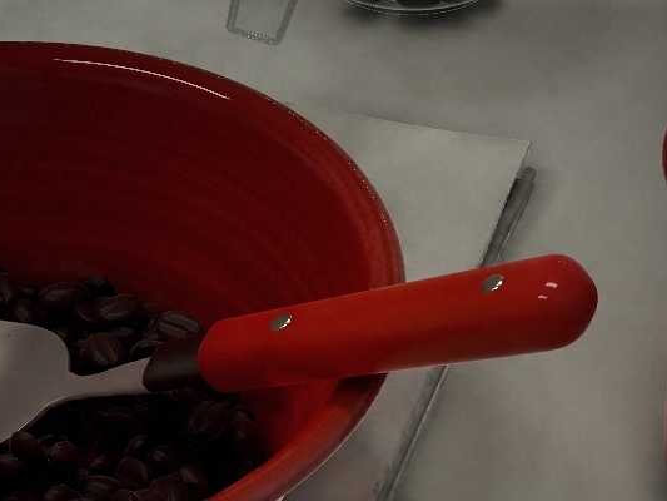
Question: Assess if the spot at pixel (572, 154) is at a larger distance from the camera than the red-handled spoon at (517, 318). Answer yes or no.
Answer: yes

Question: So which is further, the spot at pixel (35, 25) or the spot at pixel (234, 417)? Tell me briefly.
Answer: the spot at pixel (35, 25)

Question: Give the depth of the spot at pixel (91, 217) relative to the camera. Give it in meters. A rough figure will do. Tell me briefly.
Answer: Roughly 0.59 m.

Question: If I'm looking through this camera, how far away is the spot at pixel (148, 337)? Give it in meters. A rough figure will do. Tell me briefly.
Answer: 0.56 m, roughly.

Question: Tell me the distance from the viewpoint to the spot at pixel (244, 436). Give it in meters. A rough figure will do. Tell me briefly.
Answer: Its depth is about 0.55 m.

